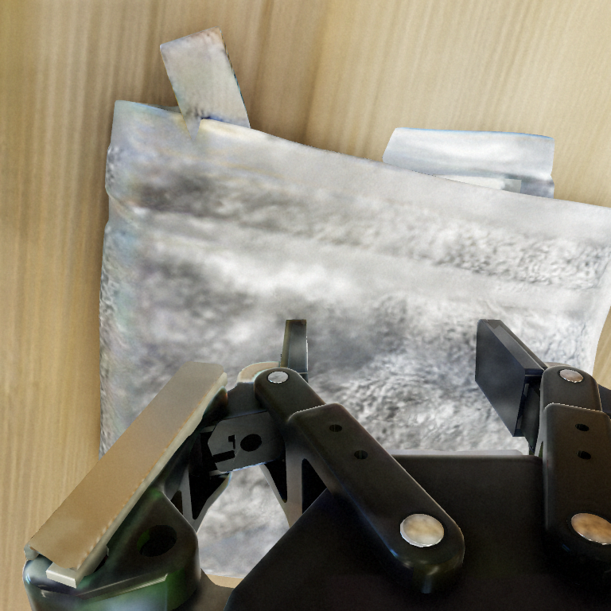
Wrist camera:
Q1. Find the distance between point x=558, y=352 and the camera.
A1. 17.0 cm

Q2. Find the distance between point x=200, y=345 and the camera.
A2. 16.2 cm

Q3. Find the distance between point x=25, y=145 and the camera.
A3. 16.3 cm

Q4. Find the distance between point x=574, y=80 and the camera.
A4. 16.0 cm

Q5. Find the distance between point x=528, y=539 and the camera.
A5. 7.7 cm

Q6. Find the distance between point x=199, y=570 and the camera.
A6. 7.6 cm

